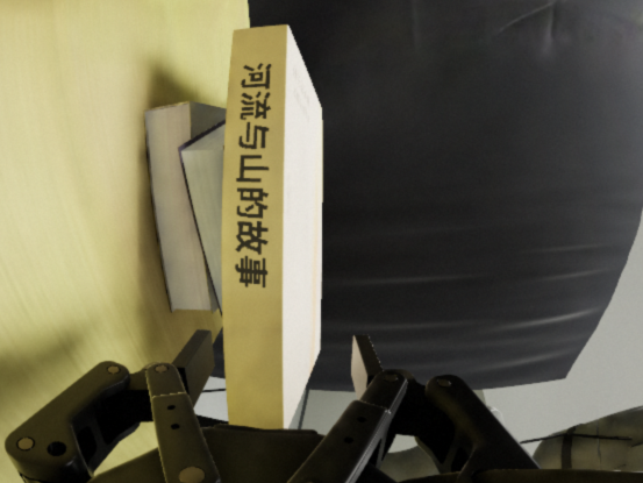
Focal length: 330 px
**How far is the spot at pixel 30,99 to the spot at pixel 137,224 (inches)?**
about 4.7 inches

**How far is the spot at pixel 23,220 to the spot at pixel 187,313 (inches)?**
about 7.3 inches

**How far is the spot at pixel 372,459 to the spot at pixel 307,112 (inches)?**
about 9.5 inches

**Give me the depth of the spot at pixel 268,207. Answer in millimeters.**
about 183 millimeters

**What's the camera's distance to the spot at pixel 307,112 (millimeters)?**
about 252 millimeters

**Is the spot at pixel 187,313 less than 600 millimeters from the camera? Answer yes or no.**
yes

